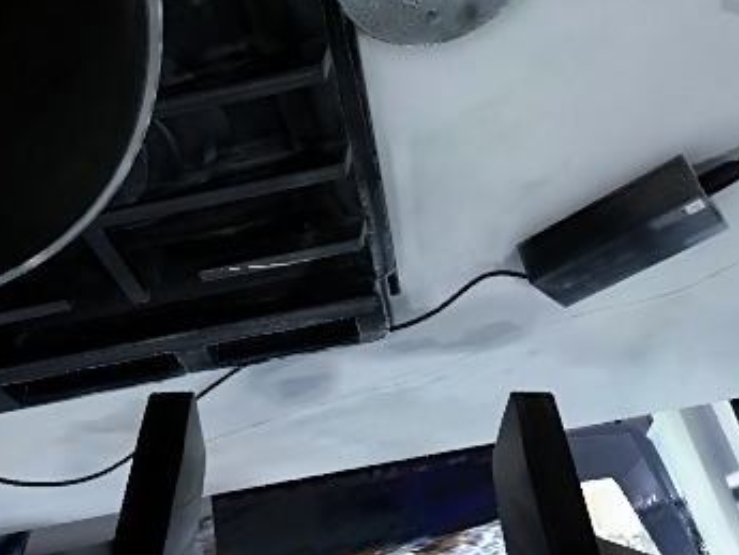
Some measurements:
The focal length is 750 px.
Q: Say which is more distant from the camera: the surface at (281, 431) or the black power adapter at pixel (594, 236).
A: surface at (281, 431)
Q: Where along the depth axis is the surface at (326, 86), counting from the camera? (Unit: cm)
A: 32.7
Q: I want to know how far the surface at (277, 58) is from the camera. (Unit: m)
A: 0.307
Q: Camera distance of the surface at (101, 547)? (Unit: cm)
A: 10.1
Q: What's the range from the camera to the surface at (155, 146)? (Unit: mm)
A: 385
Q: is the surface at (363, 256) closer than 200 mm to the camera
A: No.
